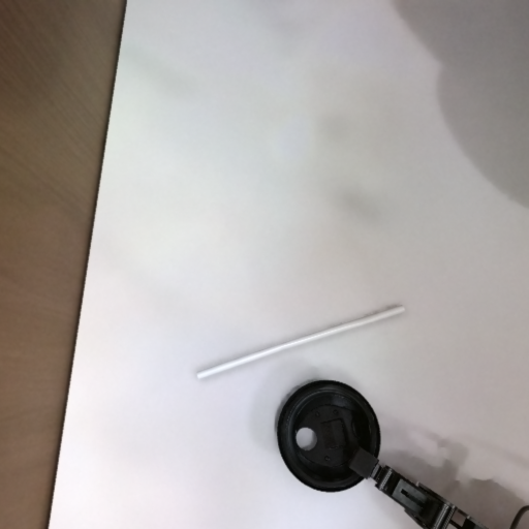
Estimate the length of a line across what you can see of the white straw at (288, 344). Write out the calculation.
Real span ≈ 21.4 cm
Endpoints: (197, 375), (403, 307)
Span in pixels = √((403 − 197)² + (375 − 307)²) = 217 px
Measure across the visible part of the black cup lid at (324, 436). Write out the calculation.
Real span ≈ 9.2 cm
Endpoints: (276, 436), (381, 436)
Span in pixels = 381 − 276 = 105 px
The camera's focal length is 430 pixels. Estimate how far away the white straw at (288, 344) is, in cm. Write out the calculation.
Depth = focal length × real span / span in pixels = 430 × 21.4 / 217 = 42.4 cm
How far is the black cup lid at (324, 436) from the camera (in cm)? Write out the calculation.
Depth = focal length × real span / span in pixels = 430 × 9.2 / 105 = 37.7 cm
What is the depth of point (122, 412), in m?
0.423
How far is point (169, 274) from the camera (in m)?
0.456
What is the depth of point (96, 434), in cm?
41.9
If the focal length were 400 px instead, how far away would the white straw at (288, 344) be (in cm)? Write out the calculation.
Depth = focal length × real span / span in pixels = 400 × 21.4 / 217 = 39.4 cm
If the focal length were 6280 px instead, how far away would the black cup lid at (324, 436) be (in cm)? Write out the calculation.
Depth = focal length × real span / span in pixels = 6280 × 9.2 / 105 = 550.2 cm
